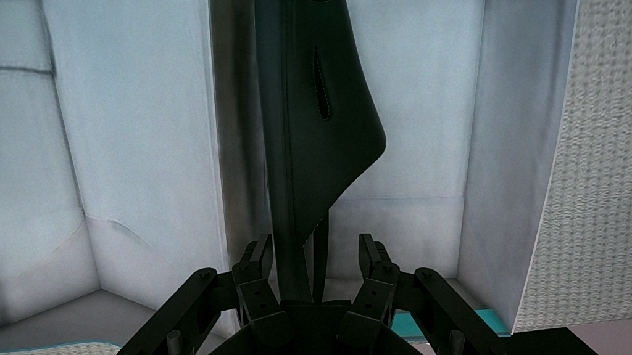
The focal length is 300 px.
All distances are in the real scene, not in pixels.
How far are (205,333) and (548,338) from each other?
23.24 inches

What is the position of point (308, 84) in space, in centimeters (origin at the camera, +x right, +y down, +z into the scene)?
(-0.4, -5.6, 18.1)

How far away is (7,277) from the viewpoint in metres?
0.265

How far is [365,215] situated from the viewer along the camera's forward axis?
0.312 m

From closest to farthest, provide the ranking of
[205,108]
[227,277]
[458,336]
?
1. [458,336]
2. [227,277]
3. [205,108]

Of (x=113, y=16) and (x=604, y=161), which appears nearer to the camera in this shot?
(x=113, y=16)

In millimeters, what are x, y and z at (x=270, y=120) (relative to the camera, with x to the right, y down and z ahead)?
(-27, -34, 179)

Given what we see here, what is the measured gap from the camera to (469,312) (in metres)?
0.122

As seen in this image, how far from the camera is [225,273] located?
15.8 cm

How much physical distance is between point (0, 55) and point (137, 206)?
0.535 ft

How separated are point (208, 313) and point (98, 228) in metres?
0.221

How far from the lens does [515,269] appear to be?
0.236 metres

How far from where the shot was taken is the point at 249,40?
244mm

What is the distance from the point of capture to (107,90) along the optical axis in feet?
0.789

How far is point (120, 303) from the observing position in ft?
0.961

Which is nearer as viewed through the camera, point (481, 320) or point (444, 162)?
point (481, 320)

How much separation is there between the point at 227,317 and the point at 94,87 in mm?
215
